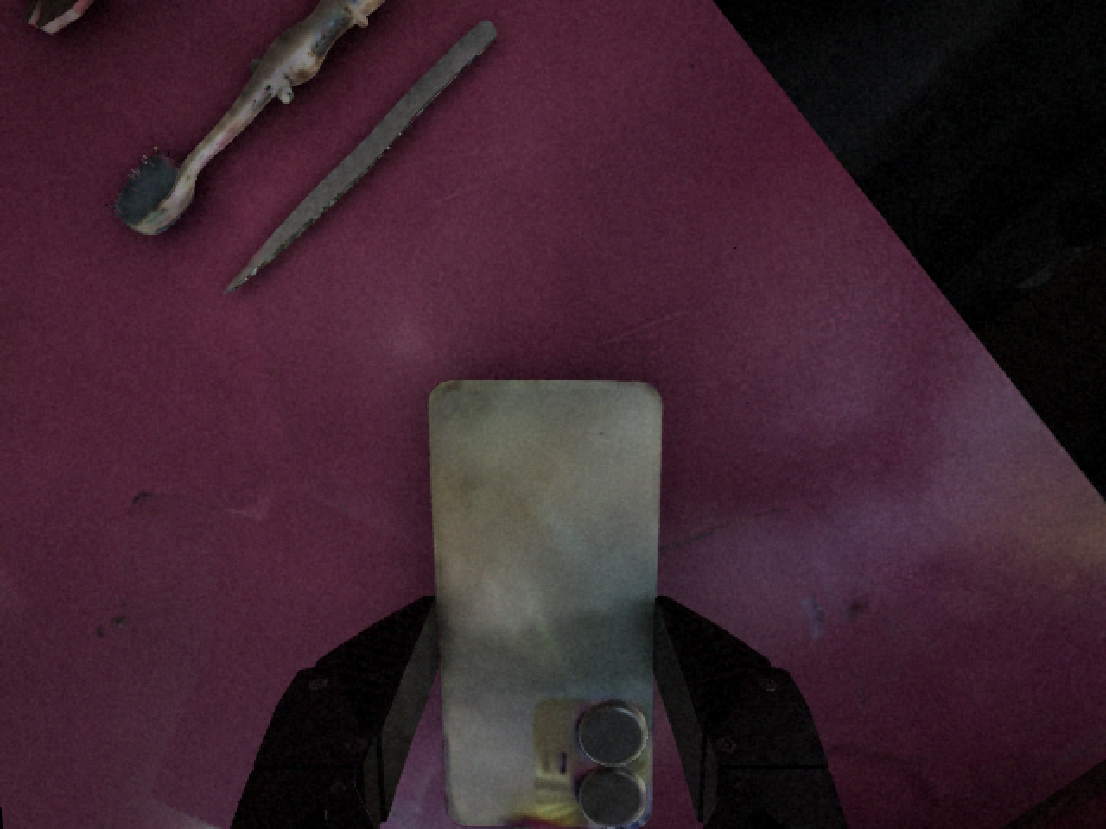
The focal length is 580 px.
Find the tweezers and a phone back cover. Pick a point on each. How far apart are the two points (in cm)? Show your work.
Tweezers: pixel (291, 230), depth ≈ 21.0 cm
Phone back cover: pixel (534, 693), depth ≈ 20.3 cm
Difference across the image ≈ 18.8 cm
Depth difference = 21.0 − 20.3 = 0.7 cm
Distance = √(difference across the image² + depth difference²) = √(18.8² + 0.7²) = 18.8 cm
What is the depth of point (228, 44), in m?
0.205
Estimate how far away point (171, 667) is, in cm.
24.8
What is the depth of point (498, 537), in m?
0.193
